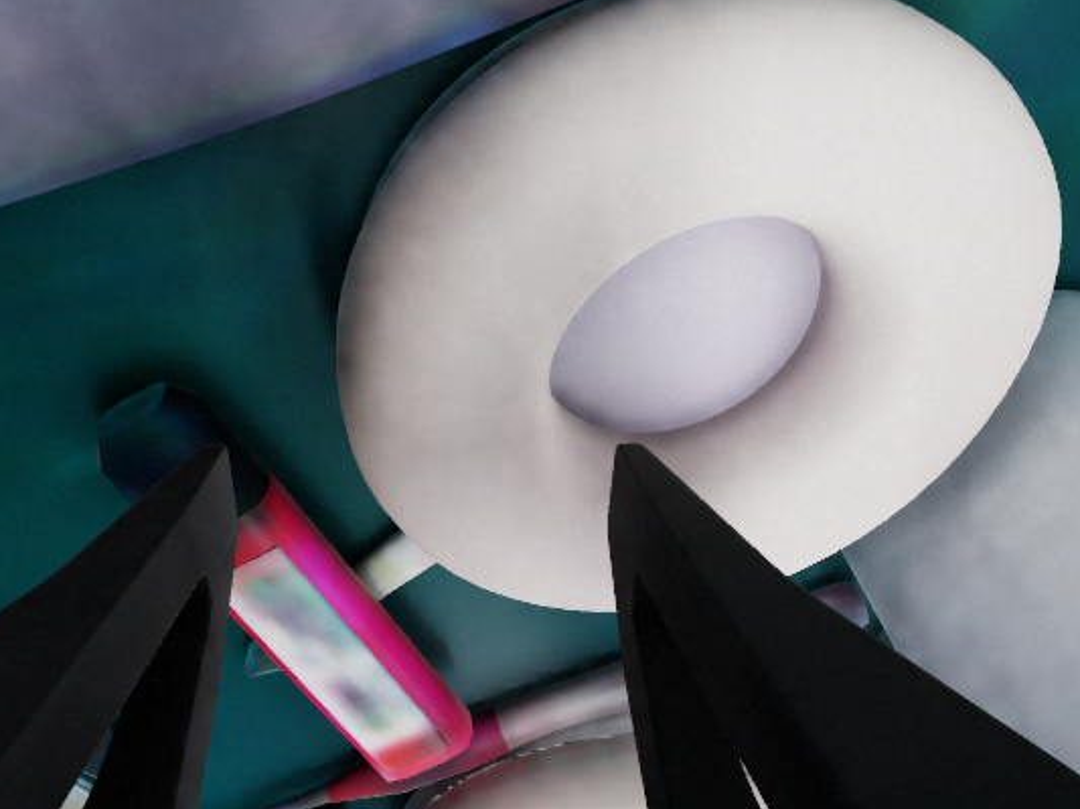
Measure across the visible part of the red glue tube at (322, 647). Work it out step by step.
Real size ≈ 1.9 cm
Edge pixels: (288, 676), (378, 602)
Apparent size = √((378 - 288)² + (676 - 602)²) = 117 px
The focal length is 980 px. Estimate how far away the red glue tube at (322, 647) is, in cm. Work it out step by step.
Depth = focal length · real size / apparent size = 980 · 1.9 / 117 = 15.9 cm
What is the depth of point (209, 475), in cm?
10.5
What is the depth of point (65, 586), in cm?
8.0
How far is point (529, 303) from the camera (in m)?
0.11
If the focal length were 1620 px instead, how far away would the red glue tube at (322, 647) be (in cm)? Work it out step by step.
Depth = focal length · real size / apparent size = 1620 · 1.9 / 117 = 26.3 cm
